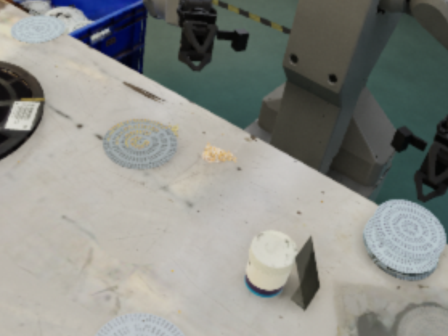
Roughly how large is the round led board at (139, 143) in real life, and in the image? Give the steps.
Real span ≈ 12.9 cm
Edge pixels: (102, 143), (178, 143)
Span in the image = 178 − 102 = 76 px
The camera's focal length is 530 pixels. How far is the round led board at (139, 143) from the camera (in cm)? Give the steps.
Distance from the camera = focal length × real span / span in the image = 530 × 12.9 / 76 = 90.0 cm
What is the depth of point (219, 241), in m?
0.758
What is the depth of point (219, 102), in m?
2.342
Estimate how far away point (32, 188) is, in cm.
73.7
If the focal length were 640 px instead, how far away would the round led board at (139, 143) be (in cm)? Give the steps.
Distance from the camera = focal length × real span / span in the image = 640 × 12.9 / 76 = 108.6 cm
